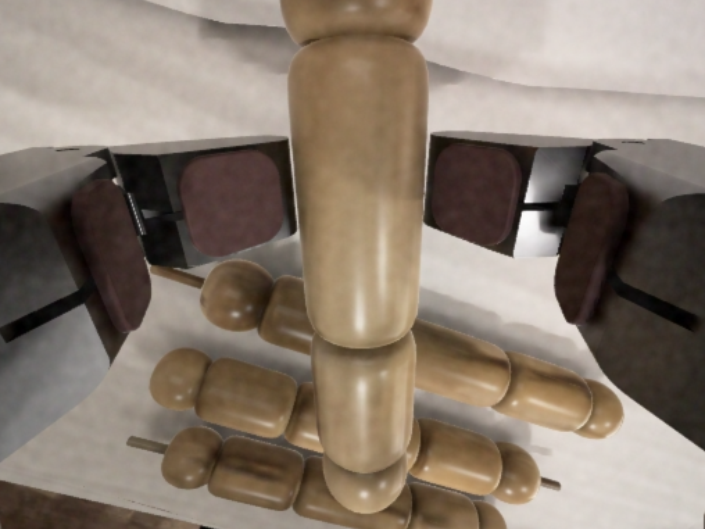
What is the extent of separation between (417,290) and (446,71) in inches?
5.50

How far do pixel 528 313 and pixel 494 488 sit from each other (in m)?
0.145

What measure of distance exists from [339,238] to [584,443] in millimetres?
350

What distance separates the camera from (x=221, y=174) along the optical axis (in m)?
0.099

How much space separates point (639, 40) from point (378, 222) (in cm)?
19.0

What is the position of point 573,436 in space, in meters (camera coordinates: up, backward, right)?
(-0.160, -0.313, 0.206)

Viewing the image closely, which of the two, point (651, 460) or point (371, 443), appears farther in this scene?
point (651, 460)

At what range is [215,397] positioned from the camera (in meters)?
0.239

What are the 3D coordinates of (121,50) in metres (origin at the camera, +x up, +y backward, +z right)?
(0.119, -0.196, -0.129)

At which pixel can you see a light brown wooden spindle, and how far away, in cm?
(262, 393), 24.8 cm

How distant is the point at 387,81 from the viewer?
0.318ft

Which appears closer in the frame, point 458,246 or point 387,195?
point 387,195

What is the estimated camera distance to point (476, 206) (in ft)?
0.357

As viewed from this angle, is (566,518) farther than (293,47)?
Yes

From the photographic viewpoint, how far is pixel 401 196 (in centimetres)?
11.1

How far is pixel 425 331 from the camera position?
0.759 feet

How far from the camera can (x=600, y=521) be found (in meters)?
0.364

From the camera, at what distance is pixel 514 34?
181 millimetres
